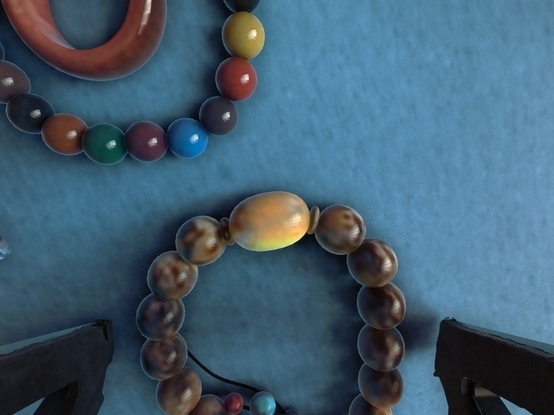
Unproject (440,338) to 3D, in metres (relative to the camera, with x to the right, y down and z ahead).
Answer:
(0.039, 0.031, 0.073)

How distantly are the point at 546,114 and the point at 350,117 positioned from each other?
4.3 centimetres

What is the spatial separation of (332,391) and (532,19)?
0.099 metres

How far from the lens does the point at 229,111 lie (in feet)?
0.201

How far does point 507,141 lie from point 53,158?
0.337 feet

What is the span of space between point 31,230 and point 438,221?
0.098 metres

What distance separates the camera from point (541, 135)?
0.226 ft

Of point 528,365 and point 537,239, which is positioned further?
point 537,239

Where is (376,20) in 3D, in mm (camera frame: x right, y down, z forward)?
(20, -39, 63)

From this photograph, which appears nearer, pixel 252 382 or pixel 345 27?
pixel 345 27

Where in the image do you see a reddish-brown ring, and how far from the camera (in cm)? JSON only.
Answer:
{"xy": [128, 44], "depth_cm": 5.7}

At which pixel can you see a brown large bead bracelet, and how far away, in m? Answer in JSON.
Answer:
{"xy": [208, 235], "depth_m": 0.065}

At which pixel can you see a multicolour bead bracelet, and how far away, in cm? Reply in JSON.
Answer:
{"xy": [10, 83], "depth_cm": 6.0}

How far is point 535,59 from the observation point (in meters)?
0.065

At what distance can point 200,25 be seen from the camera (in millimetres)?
64

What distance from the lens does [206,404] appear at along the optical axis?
7.8 centimetres

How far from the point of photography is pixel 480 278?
0.077m

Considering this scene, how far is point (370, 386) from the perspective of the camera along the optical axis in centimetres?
7.4

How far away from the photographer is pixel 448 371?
70 millimetres
